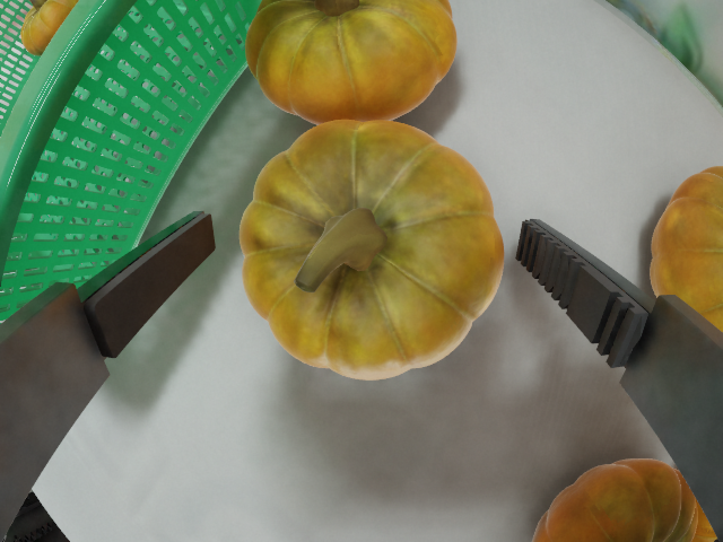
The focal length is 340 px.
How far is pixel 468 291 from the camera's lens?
0.08 meters

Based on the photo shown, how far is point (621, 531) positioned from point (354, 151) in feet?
0.49

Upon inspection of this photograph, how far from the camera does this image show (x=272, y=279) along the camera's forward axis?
85mm

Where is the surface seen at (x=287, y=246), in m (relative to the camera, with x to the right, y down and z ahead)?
(-0.019, -0.006, 0.087)

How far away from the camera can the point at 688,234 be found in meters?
0.08

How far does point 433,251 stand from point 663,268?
3.69 inches

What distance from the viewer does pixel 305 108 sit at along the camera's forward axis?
0.10 m

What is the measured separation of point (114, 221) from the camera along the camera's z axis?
0.12 meters

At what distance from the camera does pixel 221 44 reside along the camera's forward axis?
11.3 centimetres

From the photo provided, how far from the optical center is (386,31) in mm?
83

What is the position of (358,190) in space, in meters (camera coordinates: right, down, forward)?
(-0.001, -0.020, 0.085)

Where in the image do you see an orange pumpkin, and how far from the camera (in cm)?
(395, 289), 8.0 cm

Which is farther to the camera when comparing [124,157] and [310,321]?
[124,157]

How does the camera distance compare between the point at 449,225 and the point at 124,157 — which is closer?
the point at 449,225

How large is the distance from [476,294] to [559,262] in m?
0.02

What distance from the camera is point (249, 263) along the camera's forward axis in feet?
0.30

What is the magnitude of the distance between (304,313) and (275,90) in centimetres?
7.5
